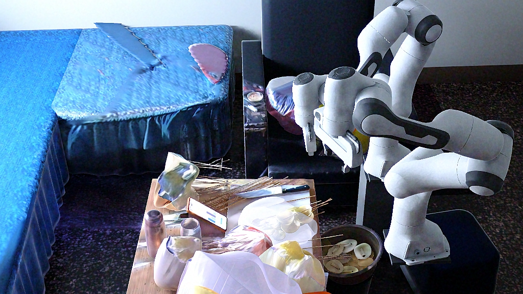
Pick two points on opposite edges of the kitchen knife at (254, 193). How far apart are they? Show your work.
Physical span ≈ 17.2 cm
Opposite edges: (238, 196), (281, 189)
Span in pixels = √((281 - 238)² + (196 - 189)²) = 44 px
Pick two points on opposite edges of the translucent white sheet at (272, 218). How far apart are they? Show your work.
Physical span ≈ 26.0 cm
Opposite edges: (248, 204), (308, 239)
Span in pixels = √((308 - 248)² + (239 - 204)²) = 69 px
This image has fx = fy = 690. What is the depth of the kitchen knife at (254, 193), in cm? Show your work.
Depth = focal length × physical span / span in pixels = 690 × 17.2 / 44 = 269.7 cm
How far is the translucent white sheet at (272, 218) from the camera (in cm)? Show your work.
Depth = focal length × physical span / span in pixels = 690 × 26.0 / 69 = 260.0 cm
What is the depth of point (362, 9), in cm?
324.6
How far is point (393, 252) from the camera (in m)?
2.369
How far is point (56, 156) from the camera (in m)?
3.185
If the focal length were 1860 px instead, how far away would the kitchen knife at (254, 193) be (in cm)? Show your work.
Depth = focal length × physical span / span in pixels = 1860 × 17.2 / 44 = 727.1 cm
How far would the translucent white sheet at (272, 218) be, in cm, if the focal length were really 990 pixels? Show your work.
Depth = focal length × physical span / span in pixels = 990 × 26.0 / 69 = 373.0 cm
